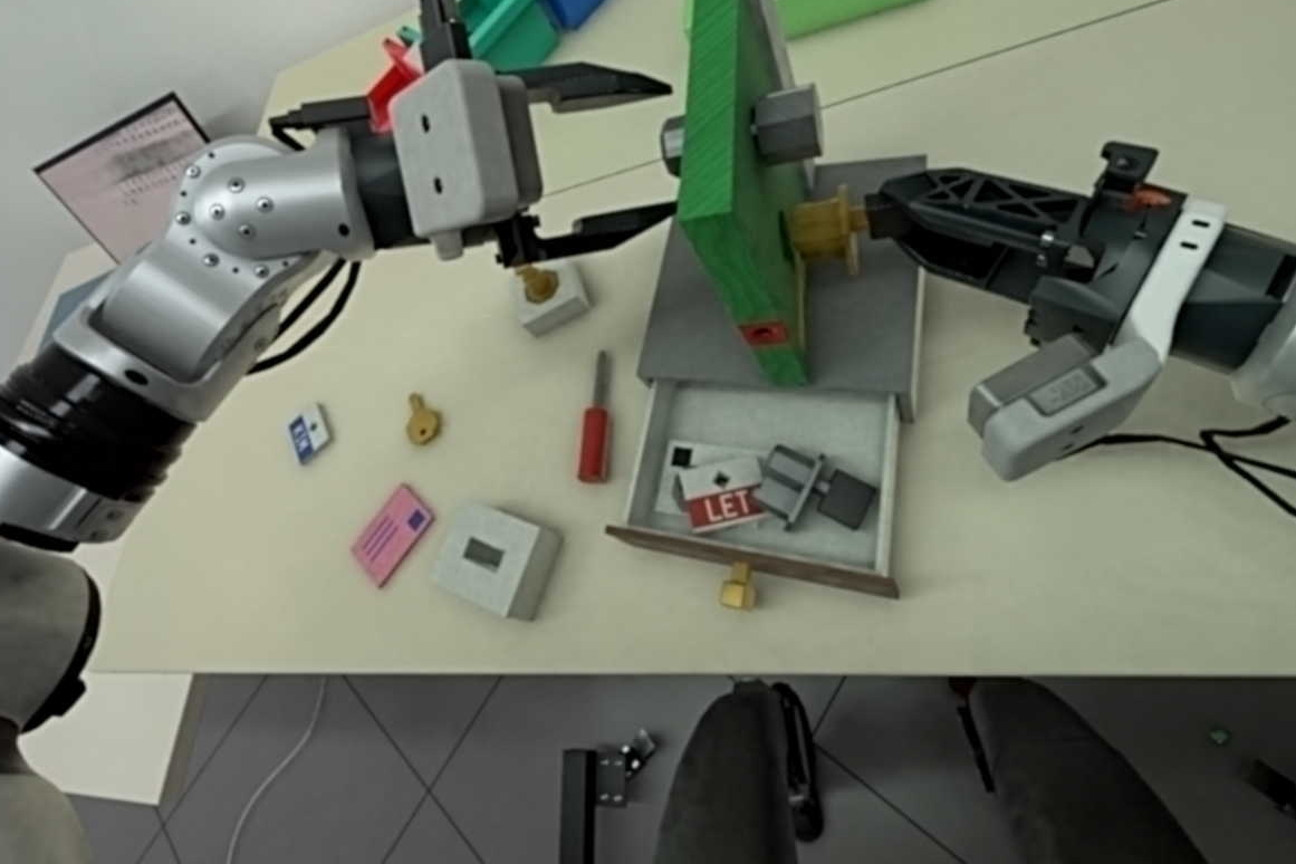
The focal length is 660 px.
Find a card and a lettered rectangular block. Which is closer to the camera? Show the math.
Card: at (381, 563), depth ≈ 49.1 cm
Lettered rectangular block: at (713, 508), depth ≈ 37.7 cm
Comparison: 37.7 < 49.1
Answer: lettered rectangular block
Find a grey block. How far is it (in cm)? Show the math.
Pixel: (508, 572)
Opposite edges: (445, 541), (547, 582)
Apparent size = √((547 - 445)² + (582 - 541)²) = 110 px
Physical size ≈ 7.3 cm
Distance from the camera = focal length · physical size / apparent size = 660 · 7.3 / 110 = 43.8 cm
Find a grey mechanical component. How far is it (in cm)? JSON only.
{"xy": [797, 473], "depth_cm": 35.8}
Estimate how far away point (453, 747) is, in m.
1.19
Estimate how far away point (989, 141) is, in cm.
43.2
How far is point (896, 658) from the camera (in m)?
0.33
